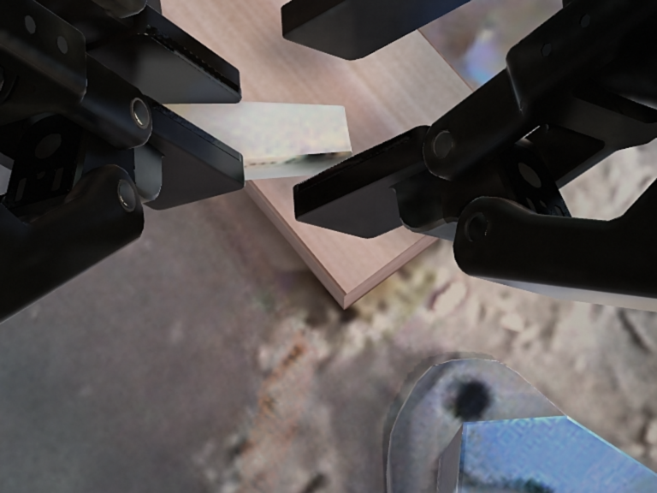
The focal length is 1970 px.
Input: Could you check which is nearer to the camera, point (429,204) or point (415,392)?
Output: point (429,204)
Input: distance camera point (507,443)
Use cm. Leave out the unit.
Output: 50.1
Input: please estimate depth for point (598,38)
Use cm. Leave out the unit.
Output: 32.7
Input: Not the pixel distance, the real one: how far is point (598,38) from point (415,392) in cm? Leave out the unit.
Output: 24.8
